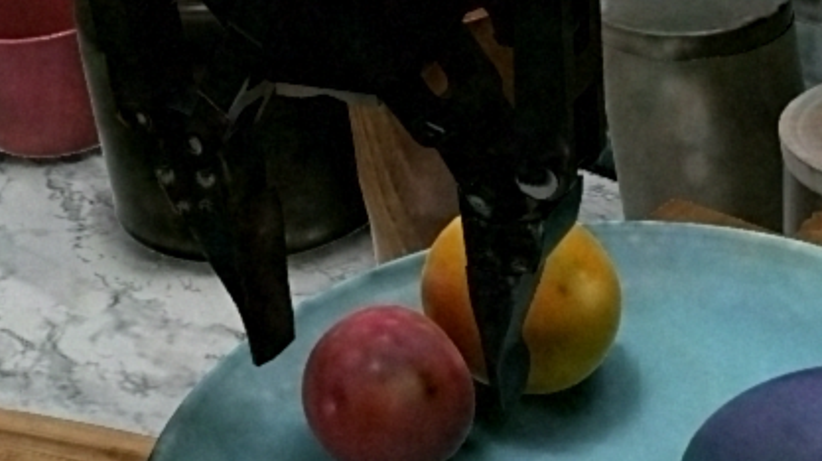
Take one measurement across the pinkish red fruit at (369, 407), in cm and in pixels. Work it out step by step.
True span ≈ 4.8 cm
Edges: (320, 444), (454, 344)
Span in pixels = √((454 − 320)² + (444 − 344)²) = 167 px
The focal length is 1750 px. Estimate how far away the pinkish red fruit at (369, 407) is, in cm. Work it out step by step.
Depth = focal length × true span / span in pixels = 1750 × 4.8 / 167 = 50.3 cm
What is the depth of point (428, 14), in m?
0.44
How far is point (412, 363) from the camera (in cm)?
49.4
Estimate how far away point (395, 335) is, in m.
0.50
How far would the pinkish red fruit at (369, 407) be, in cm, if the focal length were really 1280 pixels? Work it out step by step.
Depth = focal length × true span / span in pixels = 1280 × 4.8 / 167 = 36.8 cm
